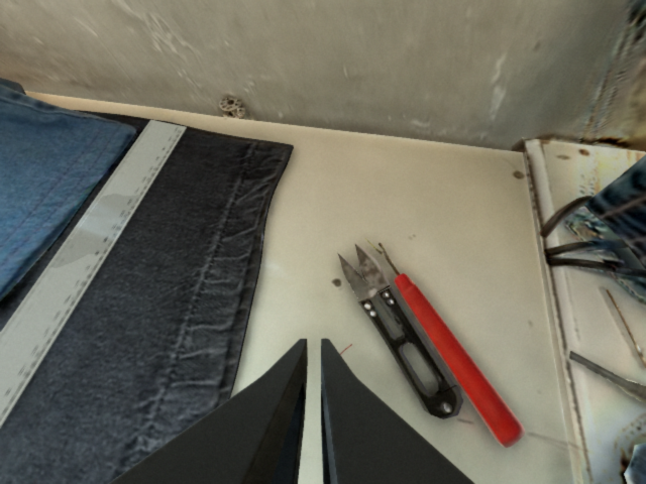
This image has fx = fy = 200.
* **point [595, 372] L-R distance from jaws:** Right by 15.8 cm.
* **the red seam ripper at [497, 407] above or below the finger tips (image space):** Below.
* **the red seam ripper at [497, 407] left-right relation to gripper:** Right.
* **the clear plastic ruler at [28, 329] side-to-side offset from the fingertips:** Left by 17.1 cm.
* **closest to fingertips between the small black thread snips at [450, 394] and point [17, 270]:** The small black thread snips.
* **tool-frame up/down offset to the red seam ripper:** Down by 4.2 cm.
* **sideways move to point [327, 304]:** Right by 0.6 cm.
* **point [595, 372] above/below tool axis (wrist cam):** Down by 3.4 cm.
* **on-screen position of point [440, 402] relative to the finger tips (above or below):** Below.
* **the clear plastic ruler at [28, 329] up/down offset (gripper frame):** Down by 1.2 cm.
